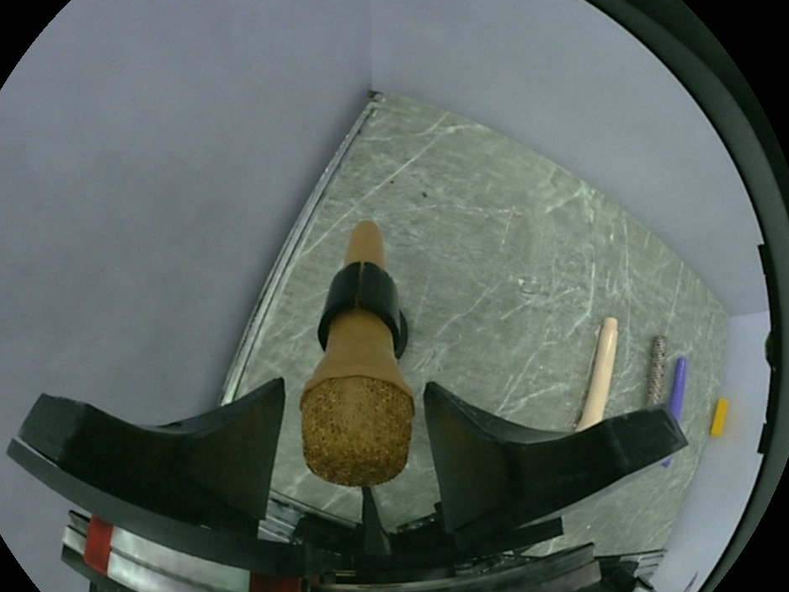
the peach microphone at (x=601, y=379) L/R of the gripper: right
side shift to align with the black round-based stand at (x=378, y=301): 13 millimeters right
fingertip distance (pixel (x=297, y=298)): 293 millimeters
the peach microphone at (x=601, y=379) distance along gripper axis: 115 millimeters
